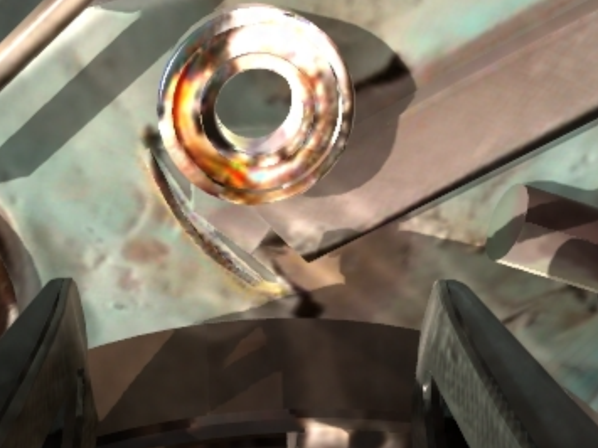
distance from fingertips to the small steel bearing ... 3.4 cm
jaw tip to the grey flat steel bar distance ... 7.7 cm
